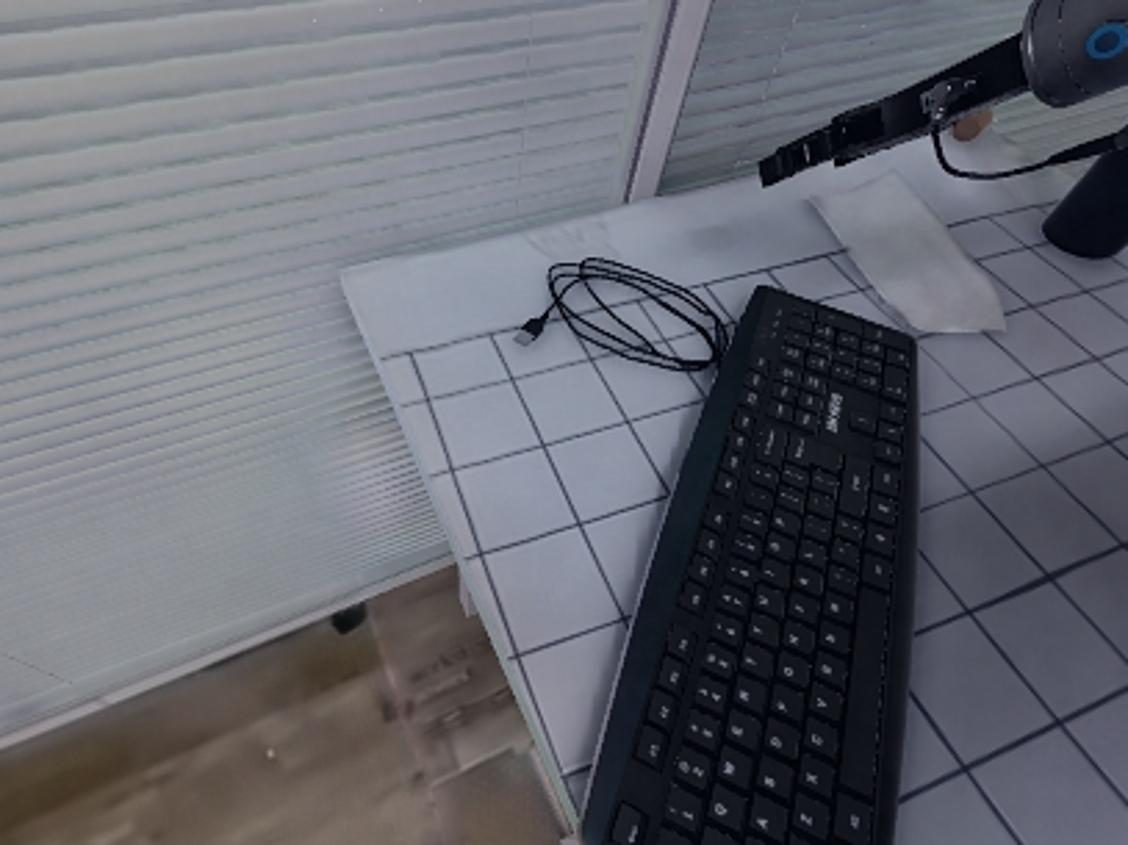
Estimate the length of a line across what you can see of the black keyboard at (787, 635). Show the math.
Actual span ≈ 16.4 cm
Edges: (632, 616), (911, 651)
Span in the image = √((911 − 632)² + (651 − 616)²) = 281 px
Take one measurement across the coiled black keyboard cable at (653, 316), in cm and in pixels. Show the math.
Actual span ≈ 14.4 cm
Edges: (554, 300), (725, 329)
Span in the image = √((725 − 554)² + (329 − 300)²) = 173 px
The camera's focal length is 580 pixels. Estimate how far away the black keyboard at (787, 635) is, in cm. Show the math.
Depth = focal length × actual span ÷ span in the image = 580 × 16.4 ÷ 281 = 33.9 cm
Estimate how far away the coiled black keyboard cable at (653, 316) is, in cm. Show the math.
Depth = focal length × actual span ÷ span in the image = 580 × 14.4 ÷ 173 = 48.3 cm
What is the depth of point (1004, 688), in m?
0.34
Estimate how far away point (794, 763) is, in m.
0.30
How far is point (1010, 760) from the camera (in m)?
0.32
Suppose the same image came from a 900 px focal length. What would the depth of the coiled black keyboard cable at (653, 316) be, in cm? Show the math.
Depth = focal length × actual span ÷ span in the image = 900 × 14.4 ÷ 173 = 74.9 cm
